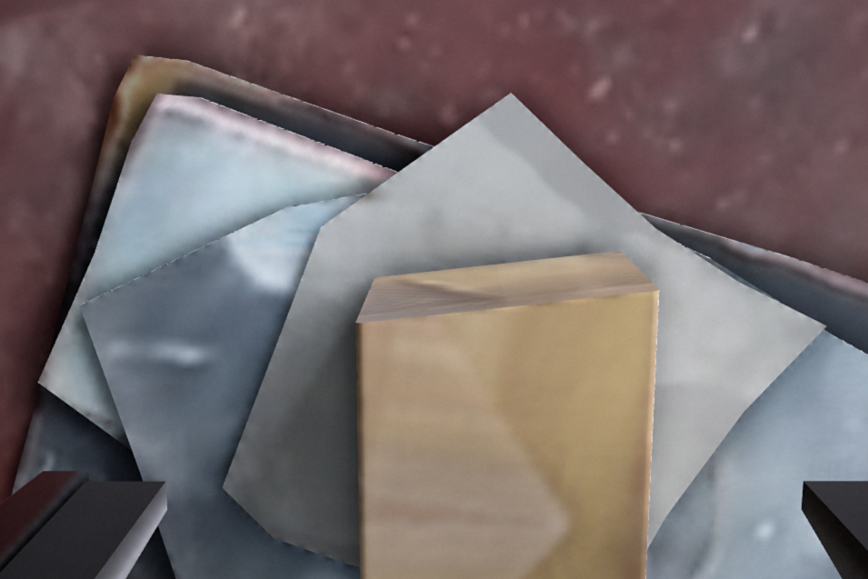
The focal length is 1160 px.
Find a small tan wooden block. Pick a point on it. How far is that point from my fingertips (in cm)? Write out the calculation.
Where the fingertips would meet: pixel (482, 557), depth ≈ 11.6 cm
Small tan wooden block: pixel (564, 375), depth ≈ 11.5 cm
Ahead = object depth − fingertip depth = 11.5 − 11.6 = -0.1 cm
Right of the fingertips ≈ 0.8 cm
Down from the fingertips ≈ -1.8 cm
Distance = √(ahead² + right² + down²) = √((-0.1)² + 0.8² + (-1.8)²) = 2.0 cm
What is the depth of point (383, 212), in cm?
14.2
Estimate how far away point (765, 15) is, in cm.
14.7
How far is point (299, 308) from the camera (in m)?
0.144
